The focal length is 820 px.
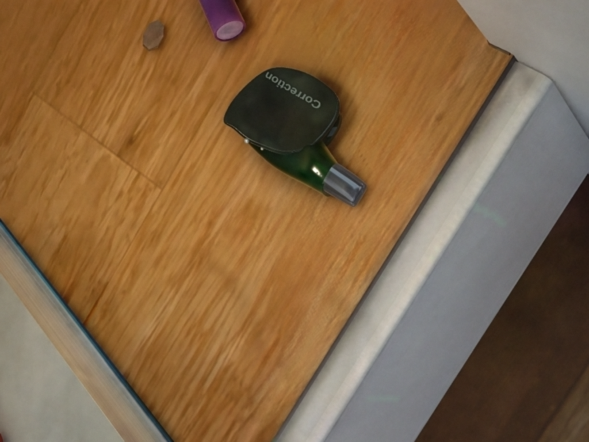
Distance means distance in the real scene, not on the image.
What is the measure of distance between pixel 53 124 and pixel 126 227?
3.80 inches

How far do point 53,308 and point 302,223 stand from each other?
0.540 feet

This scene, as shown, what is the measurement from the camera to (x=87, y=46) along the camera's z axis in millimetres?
510

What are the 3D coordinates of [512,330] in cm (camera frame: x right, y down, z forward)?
(28.7, 14.4, 107.5)

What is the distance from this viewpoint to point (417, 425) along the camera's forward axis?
19.33 inches

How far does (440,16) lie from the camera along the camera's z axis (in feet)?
1.29

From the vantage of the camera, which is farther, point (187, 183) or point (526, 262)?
point (526, 262)

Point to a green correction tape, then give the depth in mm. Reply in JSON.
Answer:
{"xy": [307, 115], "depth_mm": 398}

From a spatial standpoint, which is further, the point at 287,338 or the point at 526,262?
the point at 526,262

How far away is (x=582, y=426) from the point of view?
1.01 meters

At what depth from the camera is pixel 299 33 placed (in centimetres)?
43.2

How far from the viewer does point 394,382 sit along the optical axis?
0.42m

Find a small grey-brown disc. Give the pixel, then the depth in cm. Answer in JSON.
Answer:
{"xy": [155, 30], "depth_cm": 48.1}

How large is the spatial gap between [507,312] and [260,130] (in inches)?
29.95

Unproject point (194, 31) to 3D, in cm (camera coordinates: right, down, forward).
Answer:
(-5.8, -10.9, 46.8)

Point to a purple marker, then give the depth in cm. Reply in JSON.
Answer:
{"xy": [222, 14], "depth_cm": 43.6}

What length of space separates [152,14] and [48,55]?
0.280 ft

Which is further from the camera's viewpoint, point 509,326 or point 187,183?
point 509,326

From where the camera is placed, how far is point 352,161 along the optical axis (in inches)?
15.79

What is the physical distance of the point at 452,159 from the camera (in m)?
0.38
